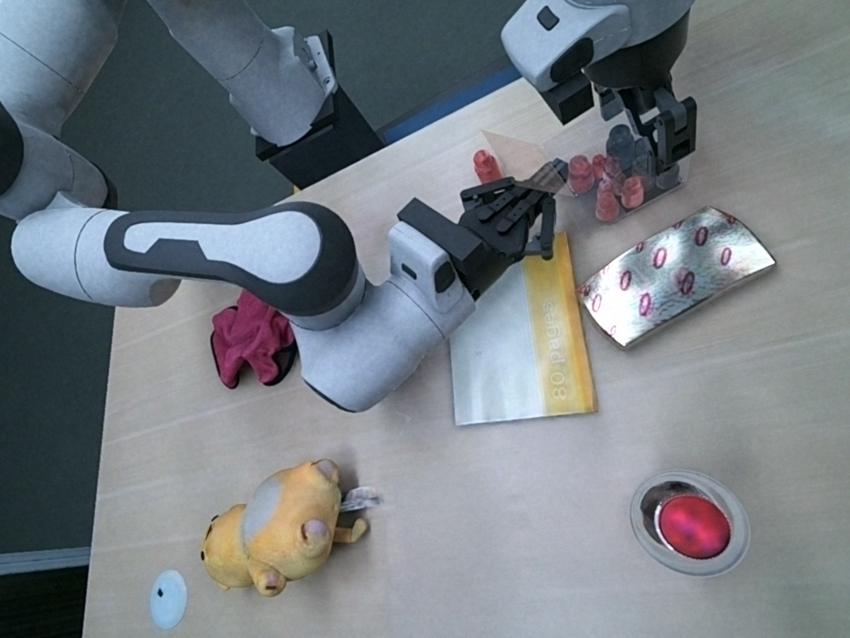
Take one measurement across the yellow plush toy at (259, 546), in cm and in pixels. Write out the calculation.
Actual size ~ 18.9 cm
Endpoints: (214, 580), (340, 488)
Size in the image = sqrt((340 - 214)**2 + (580 - 488)**2) = 156 px
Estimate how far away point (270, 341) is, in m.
0.663
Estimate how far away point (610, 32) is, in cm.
32.0
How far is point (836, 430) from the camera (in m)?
0.390
